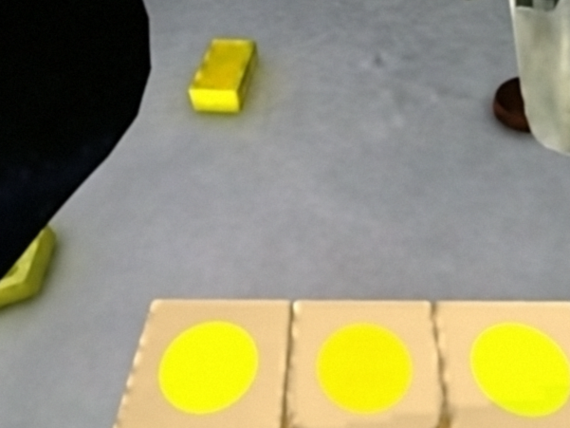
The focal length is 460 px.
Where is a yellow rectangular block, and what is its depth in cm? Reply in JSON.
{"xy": [232, 83], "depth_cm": 27.7}
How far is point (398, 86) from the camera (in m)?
0.300
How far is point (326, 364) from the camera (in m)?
0.087
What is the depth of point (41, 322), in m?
0.193
